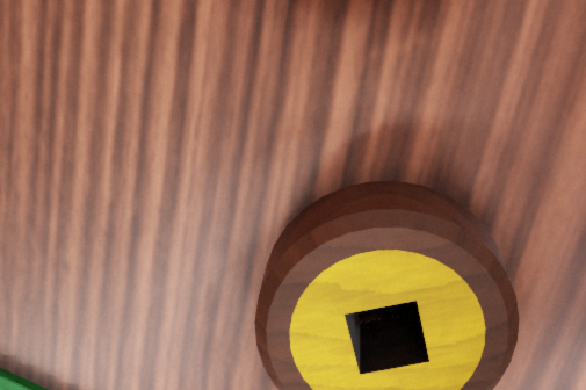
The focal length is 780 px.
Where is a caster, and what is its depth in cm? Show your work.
Position in the image: (426, 242)
Edge pixels: (260, 356), (504, 264)
Span in pixels = sqrt((504 - 260)**2 + (356 - 264)**2) = 261 px
Physical span ~ 5.1 cm
Distance = focal length * physical span / span in pixels = 780 * 5.1 / 261 = 15.2 cm
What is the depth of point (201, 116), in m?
0.153
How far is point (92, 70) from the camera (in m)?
0.149
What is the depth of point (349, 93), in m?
0.151
